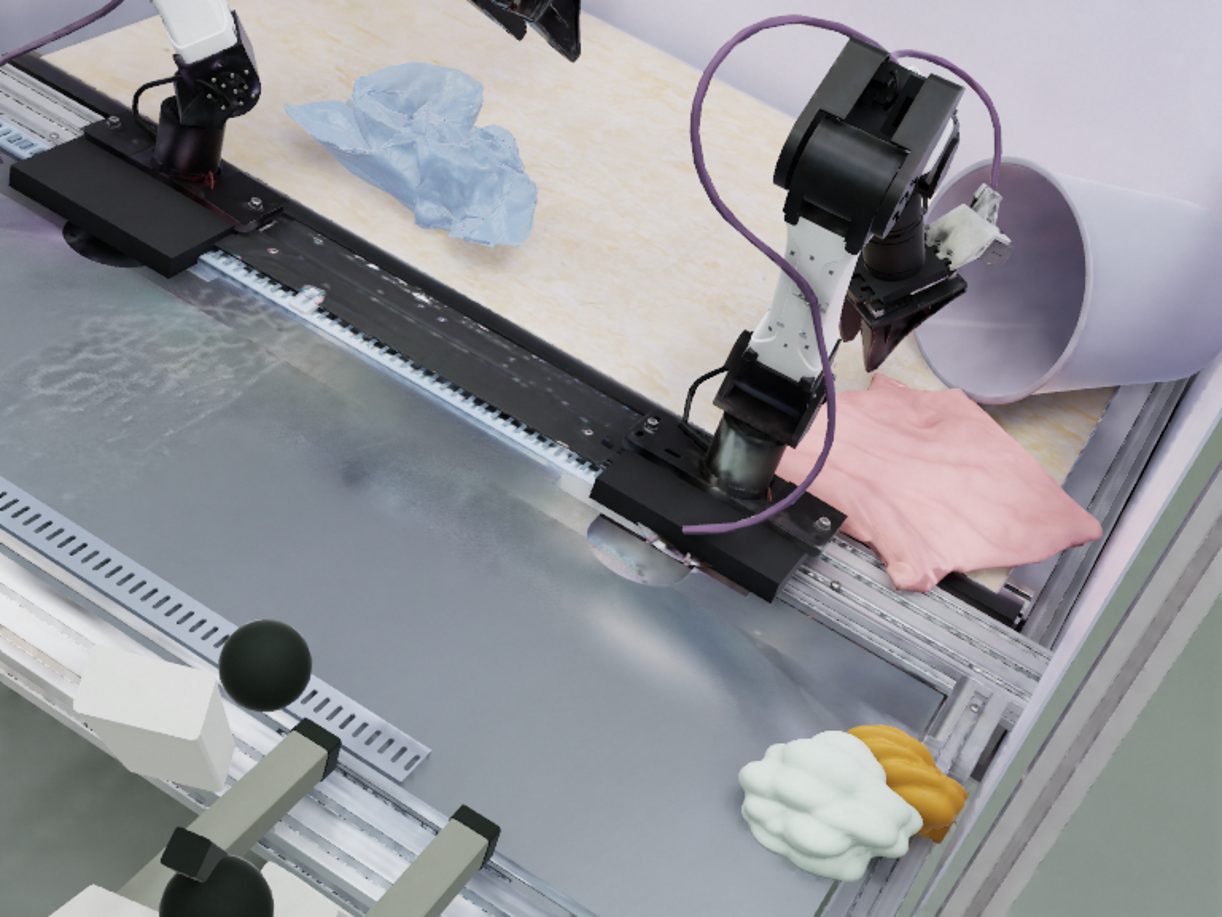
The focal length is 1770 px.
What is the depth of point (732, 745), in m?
1.334
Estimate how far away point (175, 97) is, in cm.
166.4
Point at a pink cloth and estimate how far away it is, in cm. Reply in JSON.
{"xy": [883, 475], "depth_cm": 162.2}
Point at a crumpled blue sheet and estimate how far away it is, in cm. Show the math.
Pixel: (401, 117)
Endpoints: (356, 79), (532, 222)
Size in pixels = sqrt((532 - 356)^2 + (222 - 79)^2) = 227 px
True size: about 23.6 cm
Distance from the camera = focal length * true size / size in pixels = 1770 * 23.6 / 227 = 184.0 cm
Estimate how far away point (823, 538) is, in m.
1.519
